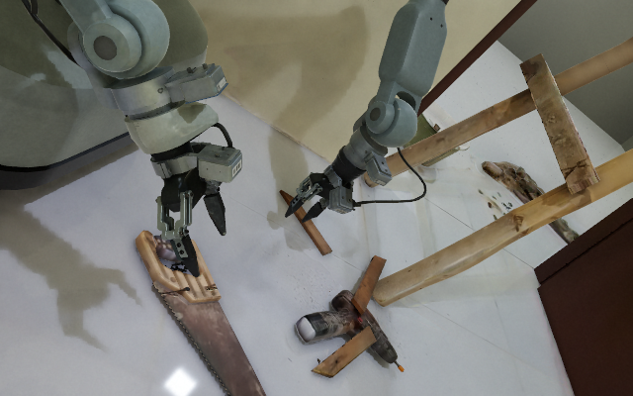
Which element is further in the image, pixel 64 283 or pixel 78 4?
pixel 64 283

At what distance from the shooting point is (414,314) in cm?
157.6

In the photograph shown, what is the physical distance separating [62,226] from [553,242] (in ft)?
6.827

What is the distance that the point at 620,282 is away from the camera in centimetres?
191.8

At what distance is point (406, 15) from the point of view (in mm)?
1233

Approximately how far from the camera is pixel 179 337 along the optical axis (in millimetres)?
1058

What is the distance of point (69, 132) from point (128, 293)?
278 mm

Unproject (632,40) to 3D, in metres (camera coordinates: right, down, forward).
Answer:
(0.738, -0.369, 1.530)

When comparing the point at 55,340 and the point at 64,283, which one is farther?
the point at 64,283

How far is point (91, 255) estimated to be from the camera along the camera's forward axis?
104.8cm

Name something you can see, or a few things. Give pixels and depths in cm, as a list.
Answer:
- cordless drill (343, 323): 129.2 cm
- light brown wood offcut (353, 349): 127.7 cm
- long wooden pole (586, 182): 129.7 cm
- hand saw (173, 286): 109.0 cm

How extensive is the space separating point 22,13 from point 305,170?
90.5 cm

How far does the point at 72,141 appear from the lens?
95.6 centimetres

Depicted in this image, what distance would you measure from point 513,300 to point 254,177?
0.967 metres

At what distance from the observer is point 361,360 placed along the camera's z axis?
4.347 ft

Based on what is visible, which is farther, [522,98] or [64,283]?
[522,98]

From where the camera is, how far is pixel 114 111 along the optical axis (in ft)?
3.266

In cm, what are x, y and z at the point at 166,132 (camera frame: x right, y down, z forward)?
(-17.2, -7.5, 75.0)
